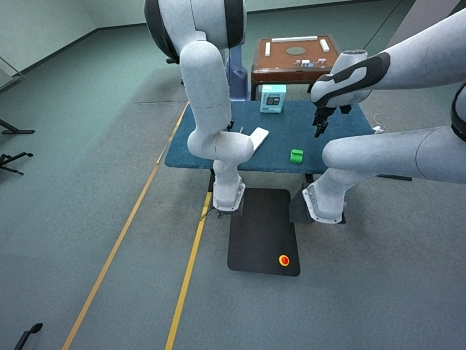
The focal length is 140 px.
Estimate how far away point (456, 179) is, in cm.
24.6
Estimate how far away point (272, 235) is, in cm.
119.6
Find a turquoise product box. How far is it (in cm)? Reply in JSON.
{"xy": [274, 95], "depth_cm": 104.3}
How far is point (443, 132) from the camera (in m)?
0.26
